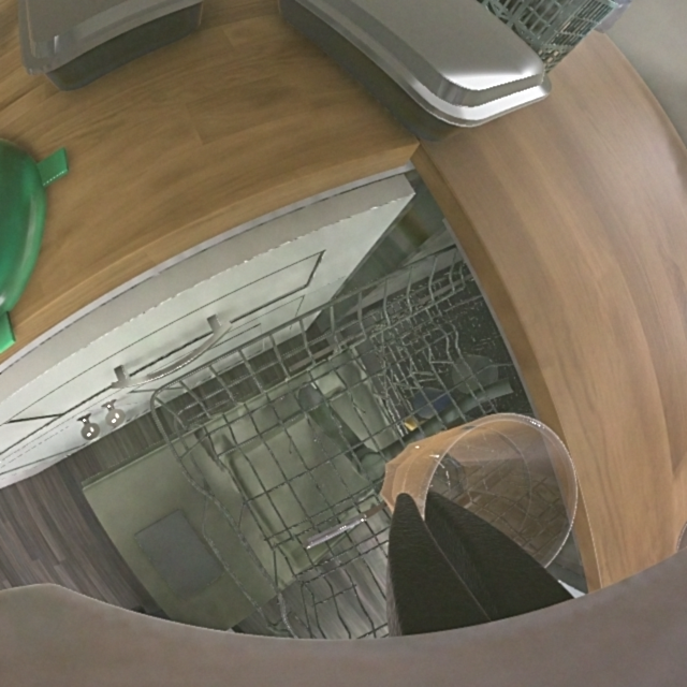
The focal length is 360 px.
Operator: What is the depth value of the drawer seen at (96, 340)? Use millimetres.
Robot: ~192 mm
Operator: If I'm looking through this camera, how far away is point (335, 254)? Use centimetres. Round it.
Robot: ~32 cm
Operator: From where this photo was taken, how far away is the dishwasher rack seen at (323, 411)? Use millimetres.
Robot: ~493 mm
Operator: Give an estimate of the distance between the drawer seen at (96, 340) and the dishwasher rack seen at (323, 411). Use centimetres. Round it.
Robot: ~34 cm
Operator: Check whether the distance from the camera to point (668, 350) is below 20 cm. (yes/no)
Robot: No
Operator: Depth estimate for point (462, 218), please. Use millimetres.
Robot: ~224 mm
